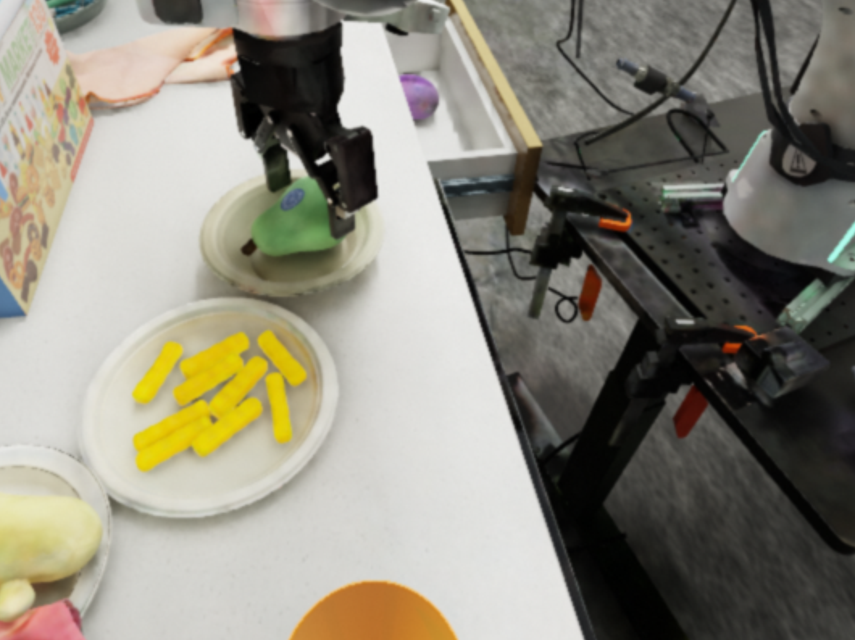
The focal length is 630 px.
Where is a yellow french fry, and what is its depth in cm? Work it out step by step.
Position in the image: (213, 439)
Opposite edges: (195, 451), (259, 402)
Span in pixels = sqrt((259 - 195)**2 + (451 - 402)**2) = 81 px
True span ~ 5.3 cm
Distance = focal length * true span / span in pixels = 630 * 5.3 / 81 = 41.2 cm
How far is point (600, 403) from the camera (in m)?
1.020
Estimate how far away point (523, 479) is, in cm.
43.1
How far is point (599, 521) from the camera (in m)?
1.210
